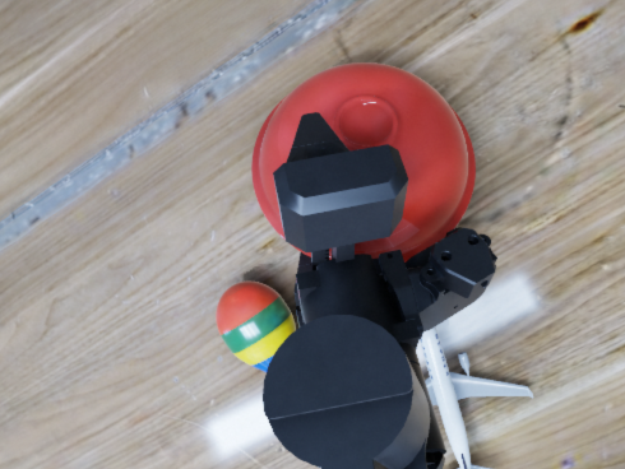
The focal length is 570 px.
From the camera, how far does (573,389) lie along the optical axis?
0.429 m

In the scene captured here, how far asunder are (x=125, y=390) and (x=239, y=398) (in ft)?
0.347

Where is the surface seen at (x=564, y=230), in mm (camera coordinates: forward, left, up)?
(430, -194, 3)

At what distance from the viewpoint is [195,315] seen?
1.604 feet

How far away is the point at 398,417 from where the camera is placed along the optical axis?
0.194 m

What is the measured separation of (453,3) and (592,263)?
0.742 feet

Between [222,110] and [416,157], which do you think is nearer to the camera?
[416,157]

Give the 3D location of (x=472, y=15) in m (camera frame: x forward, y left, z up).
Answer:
(0.443, -0.123, 0.166)

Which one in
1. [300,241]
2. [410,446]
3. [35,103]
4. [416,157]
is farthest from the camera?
[35,103]

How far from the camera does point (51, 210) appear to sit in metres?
0.514

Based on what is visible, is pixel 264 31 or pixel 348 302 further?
pixel 264 31

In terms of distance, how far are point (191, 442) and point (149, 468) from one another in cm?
4.8

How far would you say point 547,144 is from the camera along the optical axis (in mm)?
433

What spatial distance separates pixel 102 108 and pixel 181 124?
0.241 feet

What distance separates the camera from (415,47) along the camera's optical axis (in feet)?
1.482

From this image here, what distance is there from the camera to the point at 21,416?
523mm

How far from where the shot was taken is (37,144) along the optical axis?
516 millimetres

